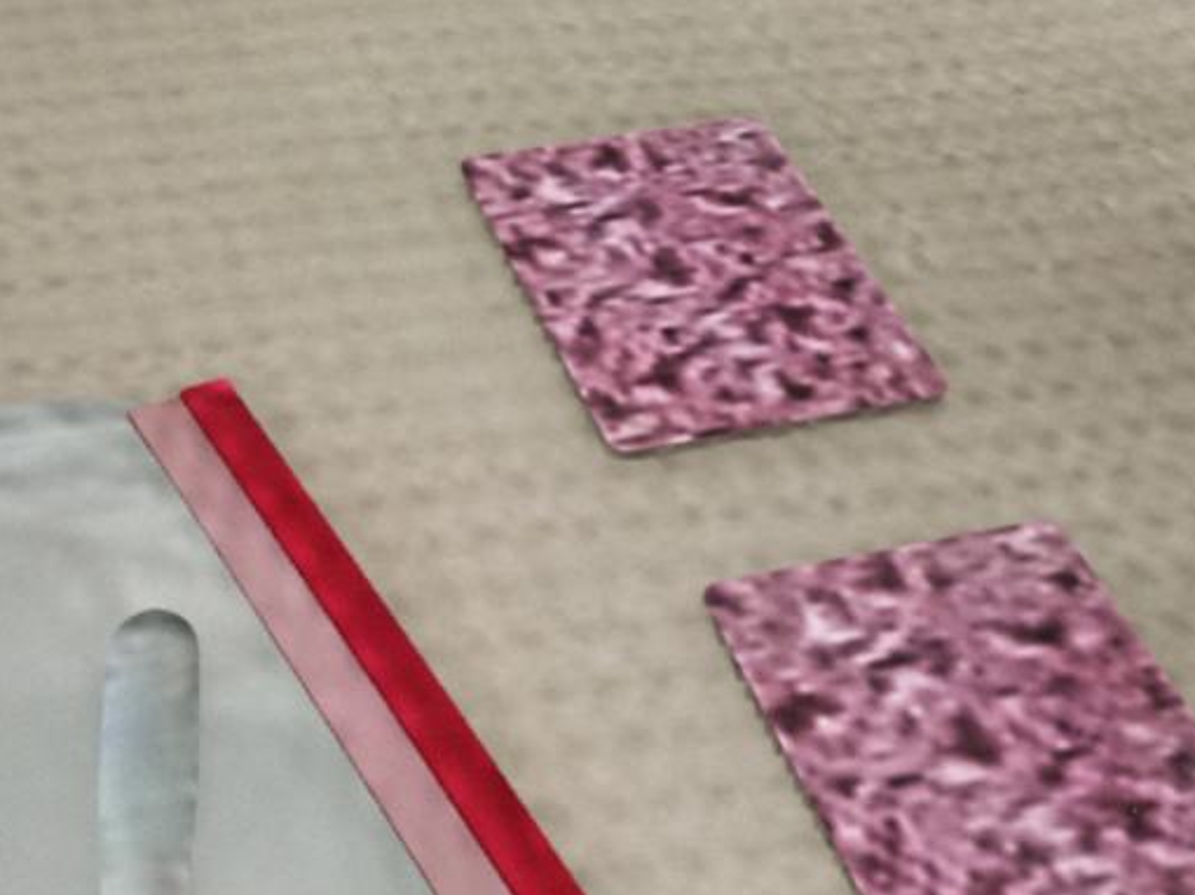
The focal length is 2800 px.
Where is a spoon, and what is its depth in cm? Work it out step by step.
Pixel: (153, 807)
Edges: (98, 837), (194, 837)
Size in pixels = 194 - 98 = 96 px
Actual size: about 1.2 cm
Depth = focal length * actual size / size in pixels = 2800 * 1.2 / 96 = 35.0 cm
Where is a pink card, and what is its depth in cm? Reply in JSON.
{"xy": [907, 668], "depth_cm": 39.9}
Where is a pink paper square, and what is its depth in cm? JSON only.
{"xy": [685, 347], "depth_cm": 45.8}
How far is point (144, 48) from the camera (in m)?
0.530
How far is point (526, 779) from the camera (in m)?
0.381
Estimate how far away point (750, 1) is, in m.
0.556
